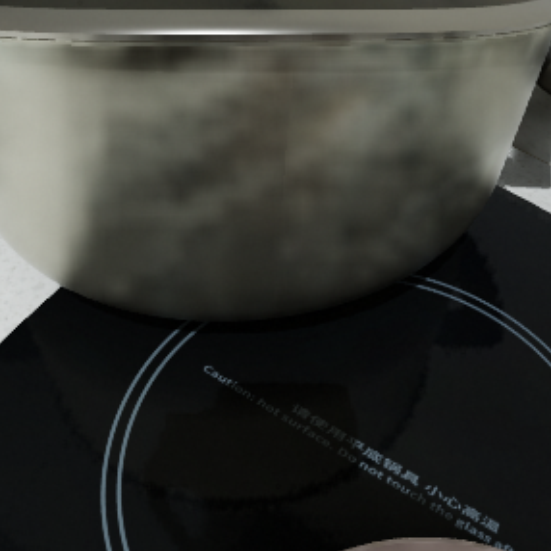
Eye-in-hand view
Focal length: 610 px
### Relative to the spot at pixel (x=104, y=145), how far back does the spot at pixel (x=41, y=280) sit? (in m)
0.103 meters

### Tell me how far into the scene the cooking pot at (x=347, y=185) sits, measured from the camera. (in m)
0.169 meters

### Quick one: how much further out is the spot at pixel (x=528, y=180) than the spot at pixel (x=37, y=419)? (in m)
0.116 meters

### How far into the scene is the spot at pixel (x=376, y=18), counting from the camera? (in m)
0.130 meters

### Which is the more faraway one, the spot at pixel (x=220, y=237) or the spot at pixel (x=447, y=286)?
The spot at pixel (x=447, y=286)

